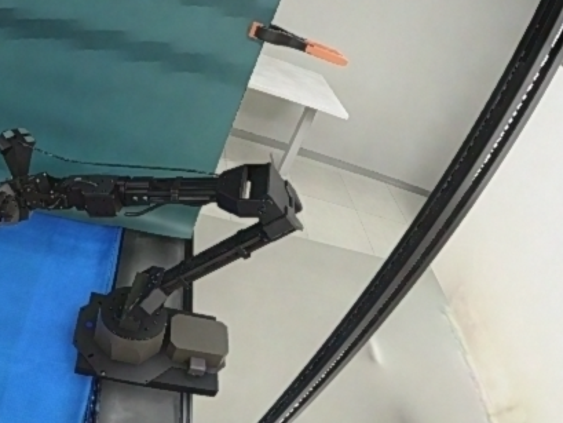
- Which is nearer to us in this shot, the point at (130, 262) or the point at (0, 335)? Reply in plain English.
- The point at (0, 335) is closer.
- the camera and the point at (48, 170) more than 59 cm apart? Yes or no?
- yes
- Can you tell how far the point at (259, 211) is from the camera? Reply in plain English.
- Roughly 58 cm from the viewpoint.
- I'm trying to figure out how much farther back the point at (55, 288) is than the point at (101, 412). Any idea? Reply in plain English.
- The point at (55, 288) is farther by 16 cm.
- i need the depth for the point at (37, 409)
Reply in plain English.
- Looks like 63 cm.
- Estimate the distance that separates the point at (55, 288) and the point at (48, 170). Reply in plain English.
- That's roughly 31 cm.
